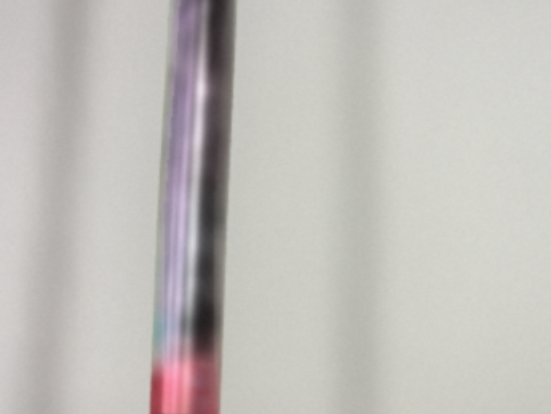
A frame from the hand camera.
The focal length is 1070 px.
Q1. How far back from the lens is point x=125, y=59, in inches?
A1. 7.3 inches

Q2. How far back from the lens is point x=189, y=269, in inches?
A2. 3.9 inches

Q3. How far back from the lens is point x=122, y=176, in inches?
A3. 7.1 inches

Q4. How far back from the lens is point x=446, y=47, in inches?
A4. 7.4 inches

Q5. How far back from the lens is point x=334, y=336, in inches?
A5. 7.0 inches

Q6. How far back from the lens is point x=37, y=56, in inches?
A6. 7.2 inches

